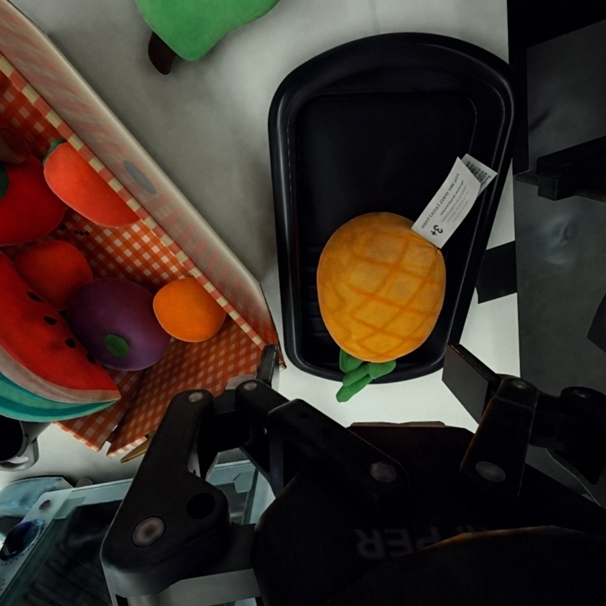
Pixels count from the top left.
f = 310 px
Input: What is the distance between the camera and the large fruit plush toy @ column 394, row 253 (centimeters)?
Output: ~17.1 centimeters
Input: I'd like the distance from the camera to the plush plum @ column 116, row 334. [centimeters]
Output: ~22.7 centimeters
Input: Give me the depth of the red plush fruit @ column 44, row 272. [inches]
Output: ~8.8 inches
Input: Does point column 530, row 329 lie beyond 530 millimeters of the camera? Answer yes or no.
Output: yes
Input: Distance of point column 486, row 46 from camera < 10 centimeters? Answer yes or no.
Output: no
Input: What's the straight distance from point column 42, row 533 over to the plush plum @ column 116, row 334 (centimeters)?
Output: ~31.0 centimeters
